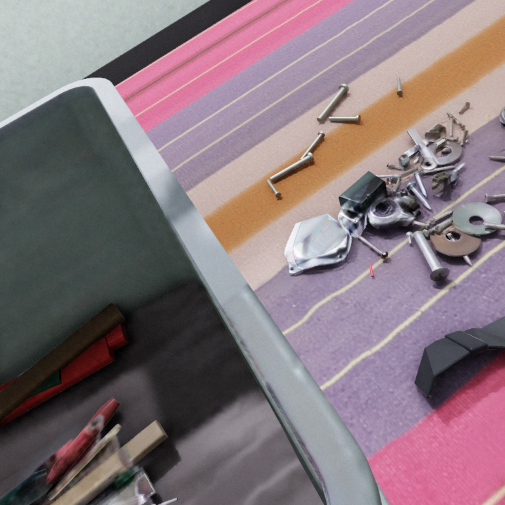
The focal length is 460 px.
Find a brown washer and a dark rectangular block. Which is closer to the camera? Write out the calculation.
Brown washer: pixel (471, 240), depth ~ 28.3 cm
Dark rectangular block: pixel (352, 197), depth ~ 31.2 cm
Comparison: 28.3 < 31.2
Closer to the camera: brown washer
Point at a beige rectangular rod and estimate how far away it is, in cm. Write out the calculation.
Pixel: (150, 440)
Edges: (103, 461), (117, 478)
Size in pixels = sqrt((117 - 103)**2 + (478 - 461)**2) = 22 px
Physical size ~ 1.1 cm
Distance from the camera = focal length * physical size / size in pixels = 460 * 1.1 / 22 = 23.0 cm
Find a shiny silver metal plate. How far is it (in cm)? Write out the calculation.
Pixel: (327, 235)
Edges: (284, 251), (350, 233)
Size in pixels = sqrt((350 - 284)**2 + (251 - 233)**2) = 68 px
Physical size ~ 4.9 cm
Distance from the camera = focal length * physical size / size in pixels = 460 * 4.9 / 68 = 33.1 cm
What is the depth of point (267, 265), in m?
0.329
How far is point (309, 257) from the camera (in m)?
0.307
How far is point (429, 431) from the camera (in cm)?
22.9
